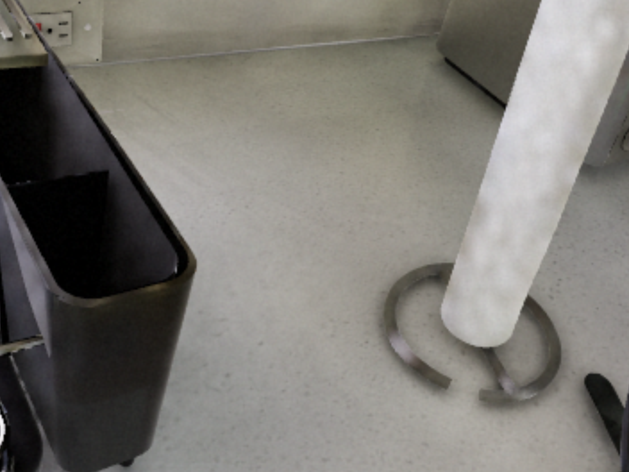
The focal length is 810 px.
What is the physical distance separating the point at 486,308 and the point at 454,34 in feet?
1.491

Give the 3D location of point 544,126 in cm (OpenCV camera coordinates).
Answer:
(13.5, -6.4, 46.6)

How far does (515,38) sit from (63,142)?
55.5 cm

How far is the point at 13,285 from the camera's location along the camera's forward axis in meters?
0.379

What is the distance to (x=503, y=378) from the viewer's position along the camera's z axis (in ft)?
1.883

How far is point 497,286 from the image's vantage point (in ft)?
1.800

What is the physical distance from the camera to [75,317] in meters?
0.314

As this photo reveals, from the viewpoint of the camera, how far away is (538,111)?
463 millimetres

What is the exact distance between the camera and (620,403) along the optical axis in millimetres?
575

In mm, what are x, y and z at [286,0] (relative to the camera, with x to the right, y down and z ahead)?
(-29, -252, 864)

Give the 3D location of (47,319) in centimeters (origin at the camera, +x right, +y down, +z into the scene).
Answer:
(-10.6, 3.3, 32.7)

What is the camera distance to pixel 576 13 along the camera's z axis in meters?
0.423

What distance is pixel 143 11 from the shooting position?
0.788 m

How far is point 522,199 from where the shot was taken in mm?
500
